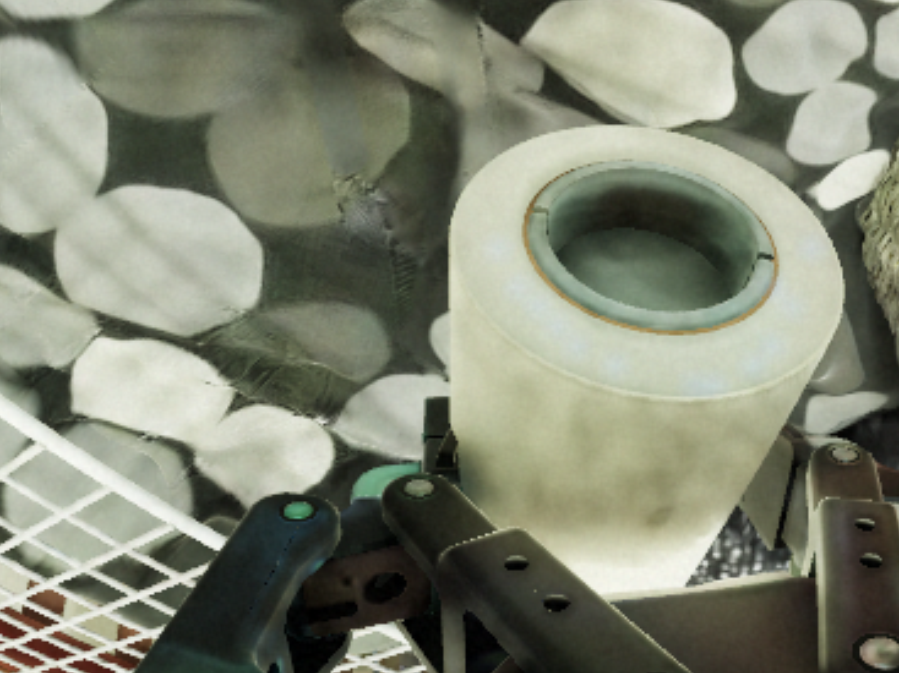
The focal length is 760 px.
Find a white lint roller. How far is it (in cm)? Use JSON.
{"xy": [684, 290], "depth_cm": 12.0}
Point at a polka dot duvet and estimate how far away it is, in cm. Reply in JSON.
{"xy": [373, 20], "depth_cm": 29.2}
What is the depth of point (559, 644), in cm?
7.2
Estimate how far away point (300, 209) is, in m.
0.339
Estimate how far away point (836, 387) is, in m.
0.423
